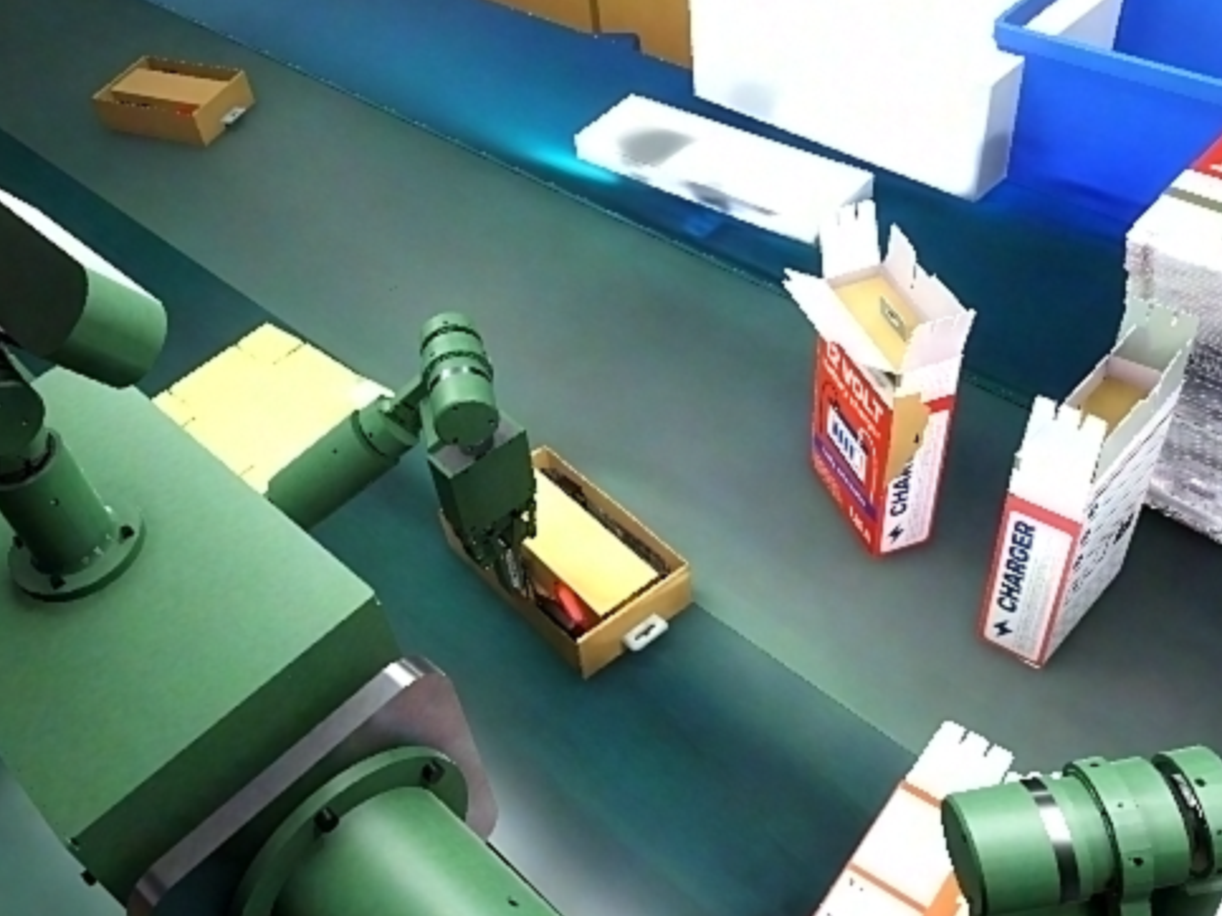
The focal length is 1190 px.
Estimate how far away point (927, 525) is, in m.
1.319
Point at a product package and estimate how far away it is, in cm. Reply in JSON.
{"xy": [846, 385], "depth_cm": 126.3}
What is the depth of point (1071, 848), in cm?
51.1
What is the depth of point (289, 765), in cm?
53.7
